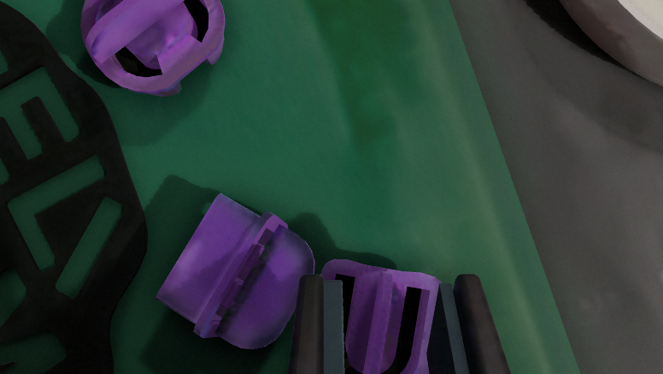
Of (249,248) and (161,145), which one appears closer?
(249,248)

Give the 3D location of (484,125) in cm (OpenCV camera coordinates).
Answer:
(3.4, -1.4, 13.8)

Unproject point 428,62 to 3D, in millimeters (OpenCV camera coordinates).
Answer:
(22, -28, 139)

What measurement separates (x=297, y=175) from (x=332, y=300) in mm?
45

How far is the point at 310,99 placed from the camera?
0.451ft

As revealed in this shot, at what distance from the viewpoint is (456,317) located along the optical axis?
96mm

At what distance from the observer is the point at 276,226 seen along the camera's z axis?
12.3 cm

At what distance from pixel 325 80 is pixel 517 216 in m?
0.052

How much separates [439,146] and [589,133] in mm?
35

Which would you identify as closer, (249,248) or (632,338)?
(249,248)

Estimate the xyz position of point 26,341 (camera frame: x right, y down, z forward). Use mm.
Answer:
(-67, 34, 132)

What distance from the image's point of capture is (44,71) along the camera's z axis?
137mm

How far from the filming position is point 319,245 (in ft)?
0.443

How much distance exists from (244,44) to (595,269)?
0.309 ft

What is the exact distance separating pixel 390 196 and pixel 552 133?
4.0 centimetres

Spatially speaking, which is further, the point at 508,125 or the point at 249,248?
the point at 508,125

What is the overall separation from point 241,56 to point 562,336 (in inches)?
3.73

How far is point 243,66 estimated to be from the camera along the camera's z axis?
0.138 meters

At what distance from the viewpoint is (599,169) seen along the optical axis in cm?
14.0

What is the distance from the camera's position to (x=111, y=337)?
0.133 metres

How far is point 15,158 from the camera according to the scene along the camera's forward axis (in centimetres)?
13.4
